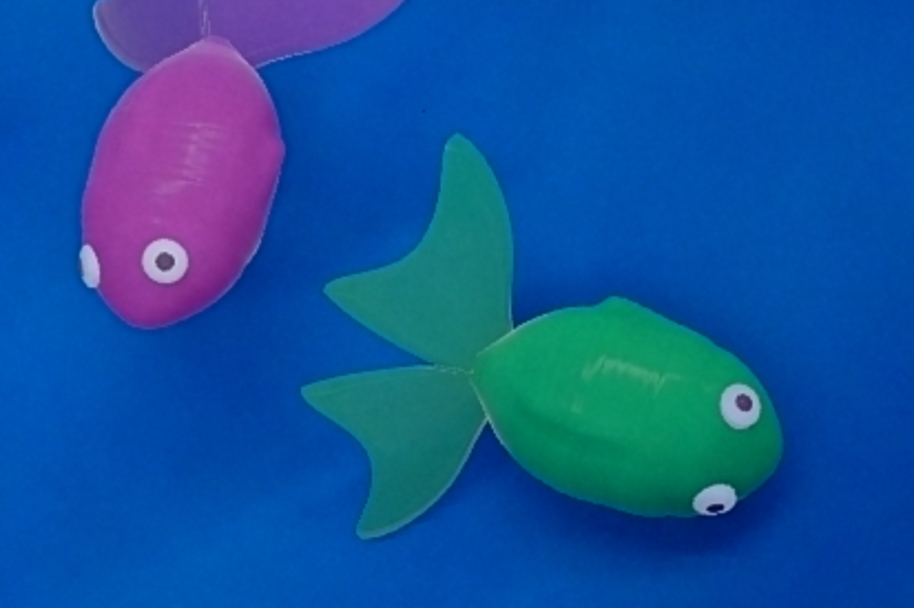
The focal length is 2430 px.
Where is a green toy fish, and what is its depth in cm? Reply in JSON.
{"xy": [658, 438], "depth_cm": 20.0}
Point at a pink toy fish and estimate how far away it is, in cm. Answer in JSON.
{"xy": [156, 147], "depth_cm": 20.1}
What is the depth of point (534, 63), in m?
0.23
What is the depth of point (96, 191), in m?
0.20
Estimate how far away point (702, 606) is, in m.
0.21
